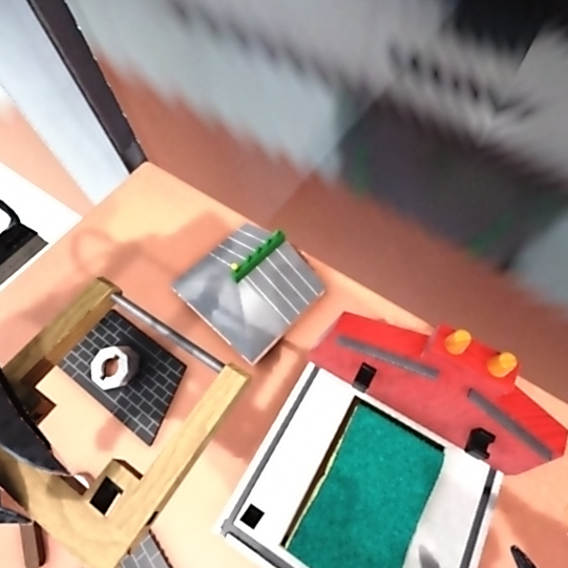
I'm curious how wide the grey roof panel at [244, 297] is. 112 mm or so.
